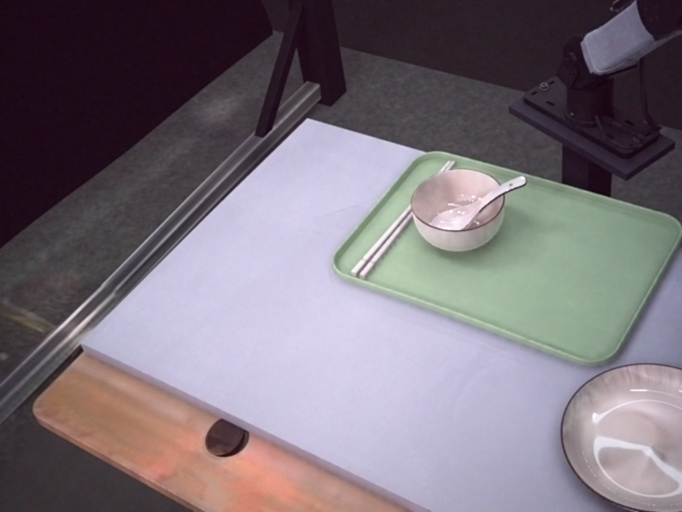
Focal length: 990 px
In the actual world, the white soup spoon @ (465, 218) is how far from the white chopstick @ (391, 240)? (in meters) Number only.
0.1

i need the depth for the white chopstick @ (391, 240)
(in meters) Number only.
1.3

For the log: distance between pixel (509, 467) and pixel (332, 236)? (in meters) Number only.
0.4

